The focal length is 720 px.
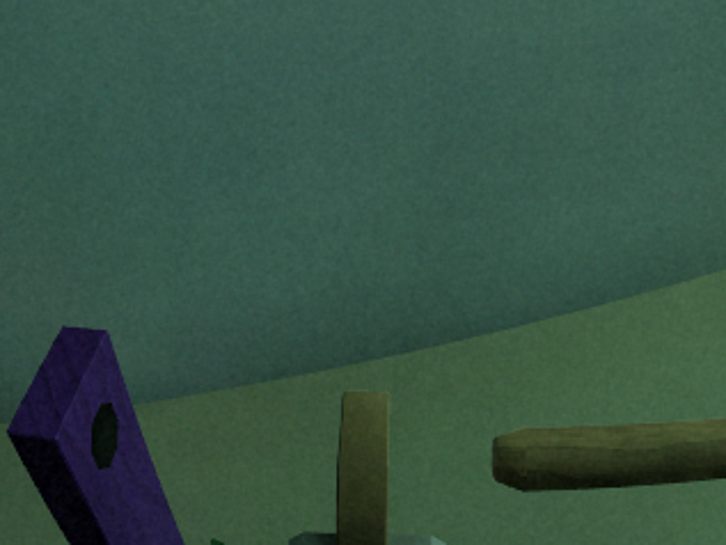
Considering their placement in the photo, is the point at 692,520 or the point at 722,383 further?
the point at 722,383

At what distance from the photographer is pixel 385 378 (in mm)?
332

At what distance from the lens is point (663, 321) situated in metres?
0.355

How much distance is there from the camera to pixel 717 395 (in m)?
0.311

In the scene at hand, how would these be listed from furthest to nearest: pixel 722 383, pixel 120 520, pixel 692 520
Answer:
1. pixel 722 383
2. pixel 692 520
3. pixel 120 520

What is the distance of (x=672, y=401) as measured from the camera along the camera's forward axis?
0.310 meters

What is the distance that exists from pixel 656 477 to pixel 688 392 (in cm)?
24.9

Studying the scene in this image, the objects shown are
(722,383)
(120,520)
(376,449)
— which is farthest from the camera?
(722,383)

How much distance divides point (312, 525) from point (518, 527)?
0.079 metres

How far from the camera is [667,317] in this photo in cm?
35.8

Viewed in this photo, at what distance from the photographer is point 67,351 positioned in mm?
99

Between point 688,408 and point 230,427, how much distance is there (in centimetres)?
20.8

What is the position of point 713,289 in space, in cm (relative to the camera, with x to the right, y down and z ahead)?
(19.8, 1.4, 37.3)

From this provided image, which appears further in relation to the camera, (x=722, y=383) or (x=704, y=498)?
(x=722, y=383)

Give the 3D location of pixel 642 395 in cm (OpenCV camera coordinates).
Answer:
(12.9, 6.0, 31.5)

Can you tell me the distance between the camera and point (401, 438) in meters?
0.303

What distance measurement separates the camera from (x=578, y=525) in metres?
0.263

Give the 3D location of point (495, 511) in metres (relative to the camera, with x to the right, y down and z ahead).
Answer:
(0.051, 0.096, 0.271)

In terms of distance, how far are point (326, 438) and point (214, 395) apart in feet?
0.191

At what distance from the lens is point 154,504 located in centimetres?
12.3

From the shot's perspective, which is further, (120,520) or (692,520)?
(692,520)

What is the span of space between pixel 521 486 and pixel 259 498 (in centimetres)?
20.4

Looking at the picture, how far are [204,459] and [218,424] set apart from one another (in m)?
0.020
